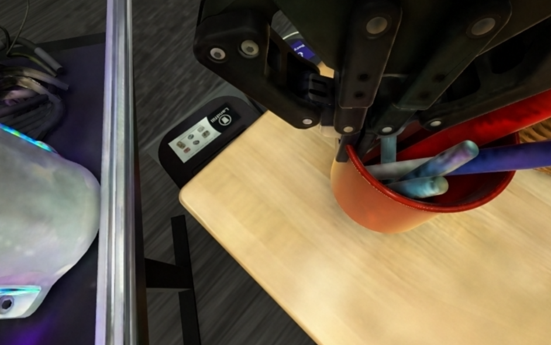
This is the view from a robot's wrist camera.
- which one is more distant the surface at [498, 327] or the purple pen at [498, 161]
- the surface at [498, 327]
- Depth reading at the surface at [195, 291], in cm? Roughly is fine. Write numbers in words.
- one hundred sixteen centimetres
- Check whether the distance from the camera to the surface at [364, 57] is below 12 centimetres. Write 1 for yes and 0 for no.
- 1
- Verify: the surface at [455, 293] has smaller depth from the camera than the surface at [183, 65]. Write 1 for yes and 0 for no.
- 1
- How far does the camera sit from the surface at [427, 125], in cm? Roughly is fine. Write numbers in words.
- twelve centimetres
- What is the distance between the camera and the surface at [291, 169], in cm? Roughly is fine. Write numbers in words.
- twenty-six centimetres
